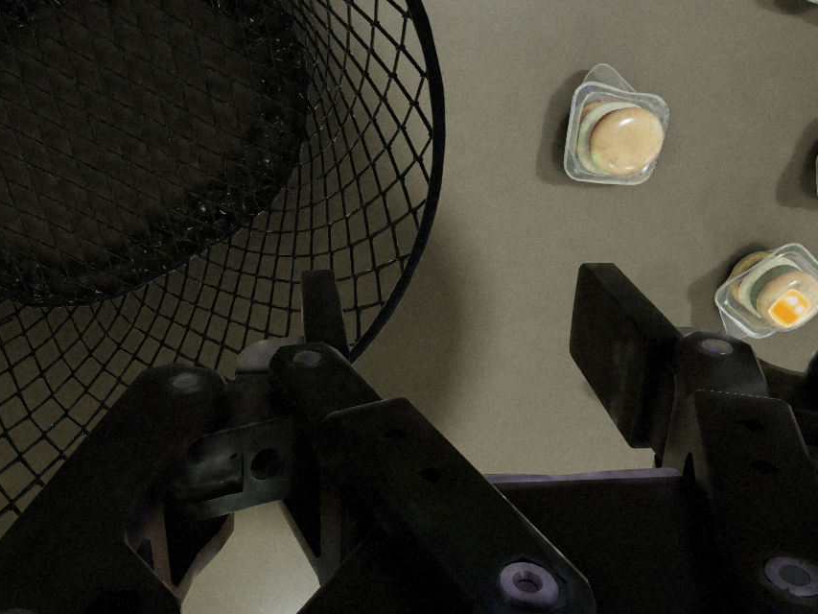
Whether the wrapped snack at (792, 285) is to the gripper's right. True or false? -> true
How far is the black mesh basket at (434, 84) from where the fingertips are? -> about 5.0 cm
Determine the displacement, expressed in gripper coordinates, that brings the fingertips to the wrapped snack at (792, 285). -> right by 15.3 cm; down by 4.6 cm; forward by 11.3 cm
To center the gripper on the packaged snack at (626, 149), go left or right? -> right
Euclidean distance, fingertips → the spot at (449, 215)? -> about 14.2 cm
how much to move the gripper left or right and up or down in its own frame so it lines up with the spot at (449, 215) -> right by 2.7 cm; down by 2.5 cm
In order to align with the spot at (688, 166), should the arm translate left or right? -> right
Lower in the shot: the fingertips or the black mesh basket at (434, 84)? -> the fingertips
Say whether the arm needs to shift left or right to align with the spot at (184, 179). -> left
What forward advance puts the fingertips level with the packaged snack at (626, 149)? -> about 11.0 cm
